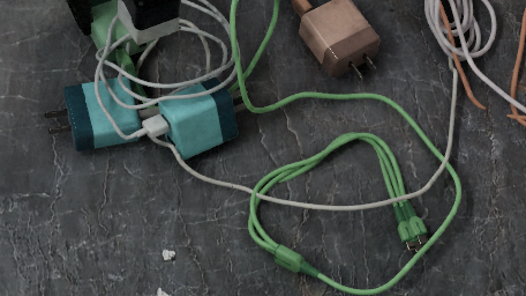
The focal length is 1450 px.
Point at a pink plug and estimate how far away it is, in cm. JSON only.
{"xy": [324, 35], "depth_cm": 102.8}
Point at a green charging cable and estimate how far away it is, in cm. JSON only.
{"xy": [381, 97], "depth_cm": 104.1}
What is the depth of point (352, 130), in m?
1.03
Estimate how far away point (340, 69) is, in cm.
103.8
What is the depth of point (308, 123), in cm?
102.9
